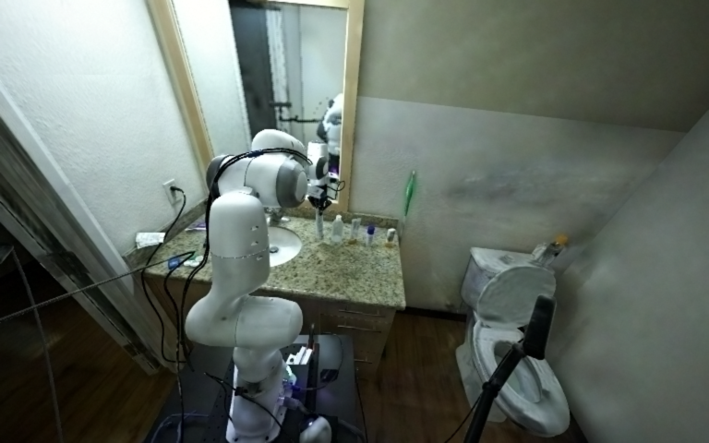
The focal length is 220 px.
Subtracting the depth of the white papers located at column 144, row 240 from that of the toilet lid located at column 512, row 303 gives 29 cm.
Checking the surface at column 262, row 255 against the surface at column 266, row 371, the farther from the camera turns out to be the surface at column 266, row 371.
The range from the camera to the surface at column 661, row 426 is 93 cm.
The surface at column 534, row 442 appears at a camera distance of 125 cm.
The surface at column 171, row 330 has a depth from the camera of 122 cm.
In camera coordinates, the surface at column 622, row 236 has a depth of 115 cm.
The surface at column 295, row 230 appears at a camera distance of 128 cm.
